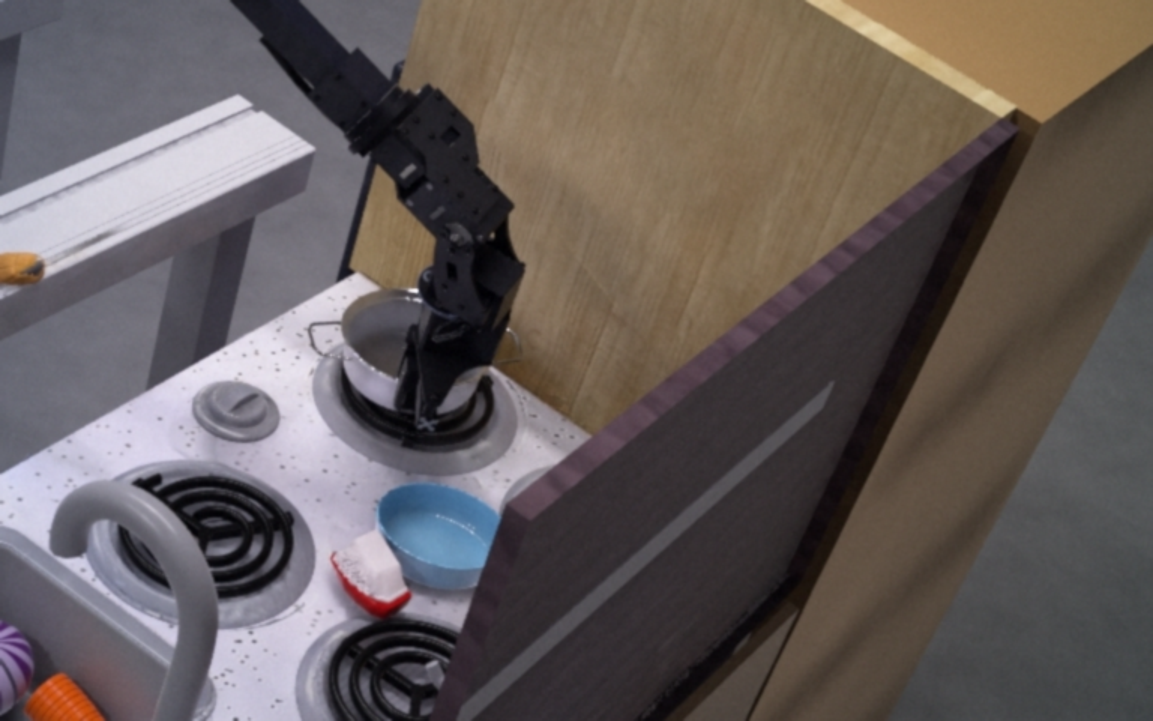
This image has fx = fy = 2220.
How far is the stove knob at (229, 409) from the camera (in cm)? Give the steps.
Physical span ≈ 5.6 cm
Edges: (192, 402), (280, 420)
Span in the image = √((280 − 192)² + (420 − 402)²) = 90 px
Distance = focal length × physical span ÷ span in the image = 2220 × 5.6 ÷ 90 = 138.1 cm
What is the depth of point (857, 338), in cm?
122.7
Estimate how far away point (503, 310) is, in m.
1.292
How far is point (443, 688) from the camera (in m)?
0.931
